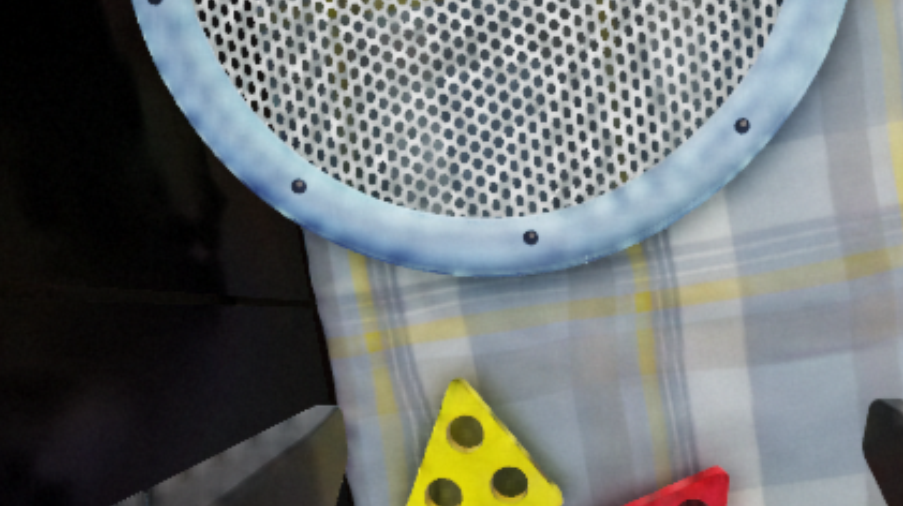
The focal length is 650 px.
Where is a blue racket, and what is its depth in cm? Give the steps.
Position in the image: (809, 41)
Edge pixels: (178, 106), (795, 106)
Span in the image = 795 - 178 = 617 px
Real span ~ 18.8 cm
Distance from the camera = focal length * real span / span in the image = 650 * 18.8 / 617 = 19.8 cm
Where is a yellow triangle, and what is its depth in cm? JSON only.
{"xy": [475, 472], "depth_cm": 20.7}
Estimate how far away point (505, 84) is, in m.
0.203
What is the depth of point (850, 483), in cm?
21.2
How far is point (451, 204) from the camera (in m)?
0.205
